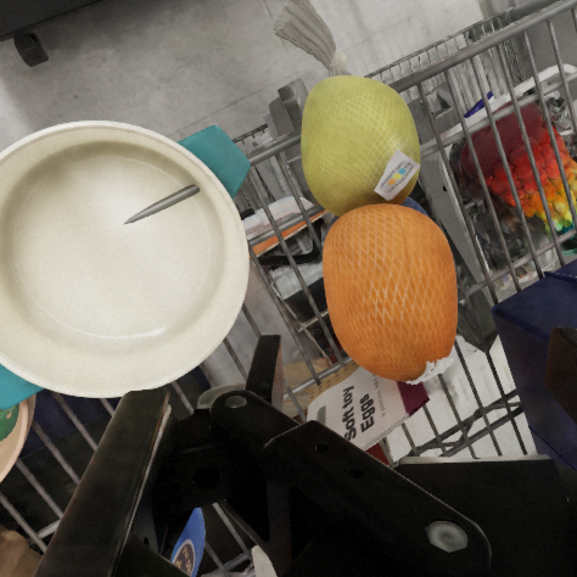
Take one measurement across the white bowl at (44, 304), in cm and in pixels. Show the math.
Physical size ≈ 12.5 cm
Opposite edges: (99, 120), (99, 398)
Size in pixels = 398 - 120 = 278 px
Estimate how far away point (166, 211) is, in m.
0.28
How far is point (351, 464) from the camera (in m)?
0.08
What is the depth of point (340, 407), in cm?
26.8
